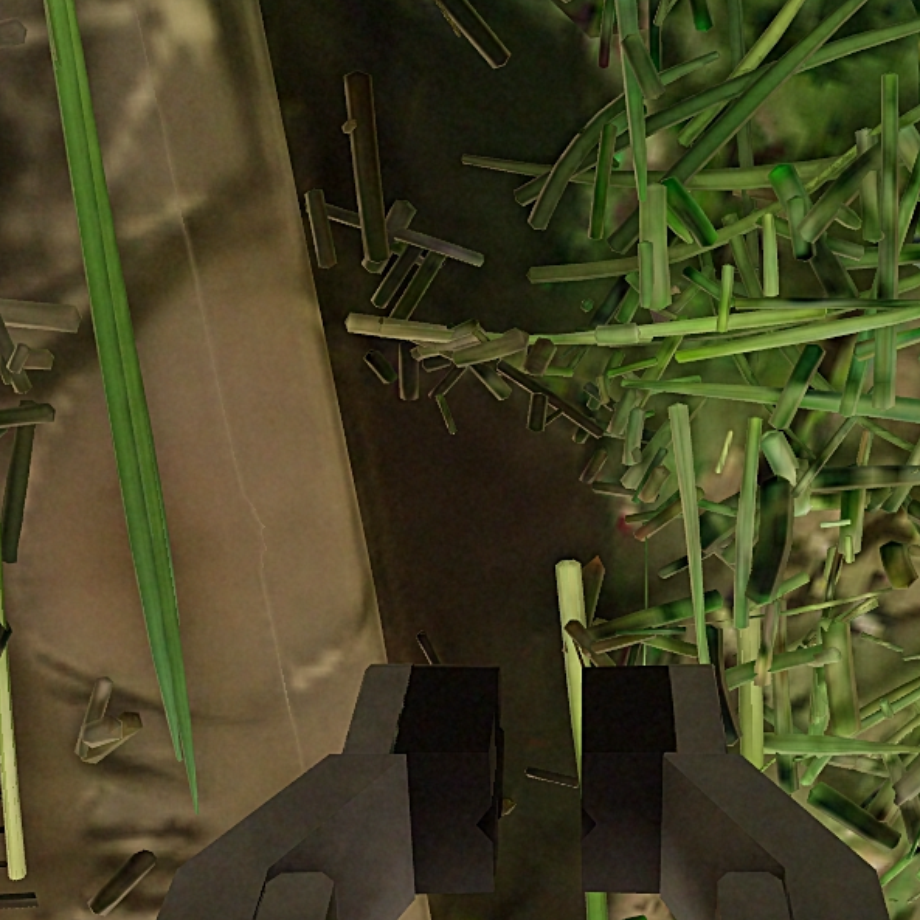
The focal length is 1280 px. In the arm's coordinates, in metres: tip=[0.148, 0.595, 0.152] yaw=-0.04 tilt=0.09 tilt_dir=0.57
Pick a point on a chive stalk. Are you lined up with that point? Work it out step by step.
Chive stalk: at (87, 179)
Where the gripper would land: (514, 280)
Error right in the image ≈ -0.089 m
Error up in the image ≈ 0.033 m
Image right, in the arm's axes = (cos(yaw), sin(yaw)) = (cos(-0.04), sin(-0.04)) = (0.999, -0.040)
Image up, in the arm's axes = (-sin(yaw), cos(yaw)) = (0.040, 0.999)
Move = error right · image right + error up · image up = -0.089 · (0.999, -0.040) + 0.033 · (0.040, 0.999) = (-0.088, 0.037) m
Goal = tip + move = (0.148, 0.595) + (-0.088, 0.037) = (0.060, 0.632) m
Length of the move = √((-0.088)² + 0.037²) = 0.095 m
Lined up (within 0.02 m)? 0.095 ≥ 0.02, so no
